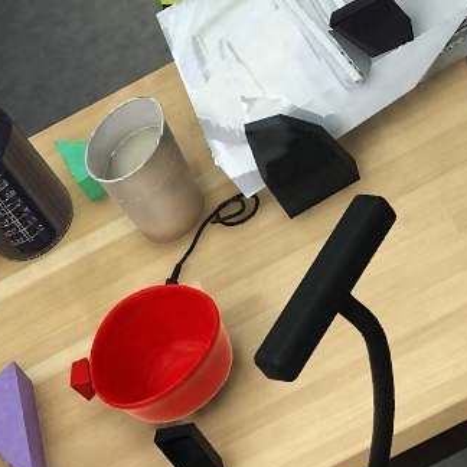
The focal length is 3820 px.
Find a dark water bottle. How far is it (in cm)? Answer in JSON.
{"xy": [9, 198], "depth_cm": 379.6}
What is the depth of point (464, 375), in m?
3.536
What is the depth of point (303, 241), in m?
3.722
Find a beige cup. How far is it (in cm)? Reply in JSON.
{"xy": [133, 157], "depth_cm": 377.5}
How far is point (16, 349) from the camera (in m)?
3.809
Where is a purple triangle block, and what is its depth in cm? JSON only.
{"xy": [3, 424], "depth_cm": 370.3}
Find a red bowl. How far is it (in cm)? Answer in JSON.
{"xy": [146, 335], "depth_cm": 369.2}
